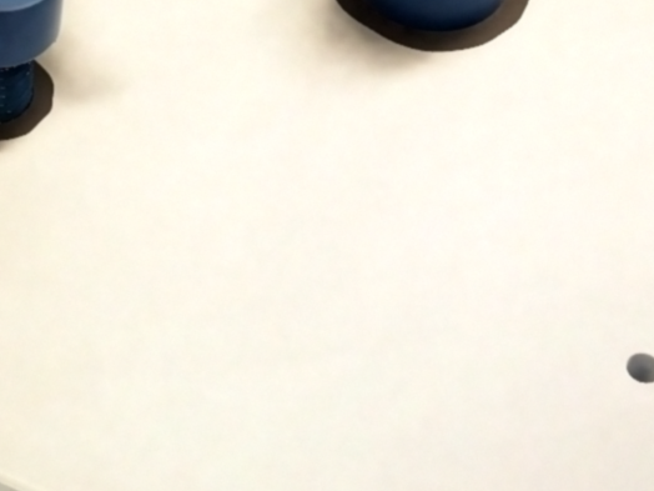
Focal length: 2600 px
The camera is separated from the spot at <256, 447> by 23 cm.
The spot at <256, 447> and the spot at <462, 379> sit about 2 cm from each other.
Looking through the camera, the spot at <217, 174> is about 25 cm away.
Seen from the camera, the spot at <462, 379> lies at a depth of 24 cm.
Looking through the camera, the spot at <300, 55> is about 26 cm away.
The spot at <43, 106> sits 25 cm from the camera.
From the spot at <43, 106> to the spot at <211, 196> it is 2 cm.
